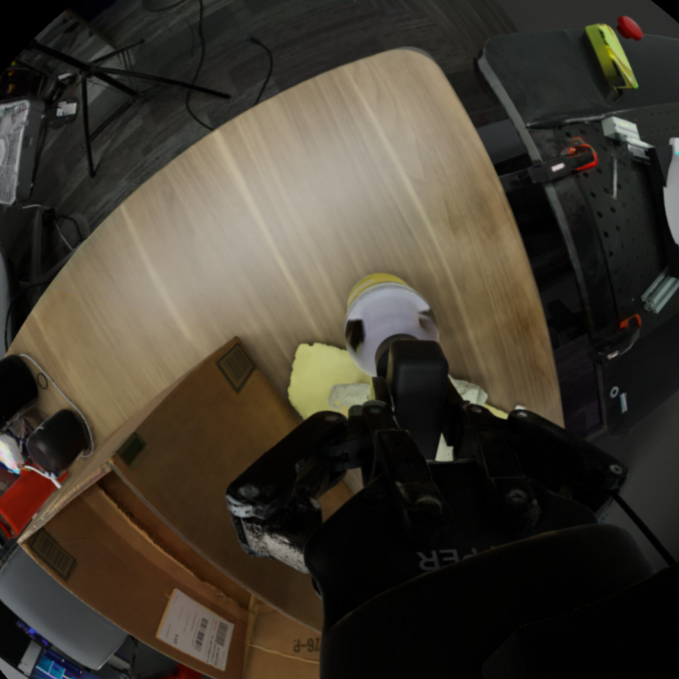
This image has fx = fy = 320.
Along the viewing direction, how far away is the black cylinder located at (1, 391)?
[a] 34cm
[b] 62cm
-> [a]
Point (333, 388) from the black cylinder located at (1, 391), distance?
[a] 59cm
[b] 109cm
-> [a]
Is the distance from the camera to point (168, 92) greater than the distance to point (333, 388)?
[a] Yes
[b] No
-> [a]
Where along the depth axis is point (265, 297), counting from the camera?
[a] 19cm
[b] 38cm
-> [b]
